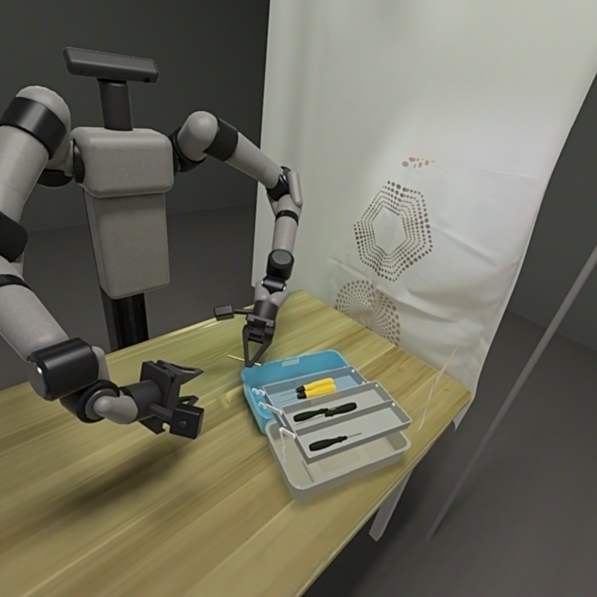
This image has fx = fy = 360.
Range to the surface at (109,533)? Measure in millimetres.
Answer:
595
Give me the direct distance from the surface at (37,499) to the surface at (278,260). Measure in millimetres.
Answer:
636
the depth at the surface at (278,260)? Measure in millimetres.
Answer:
854
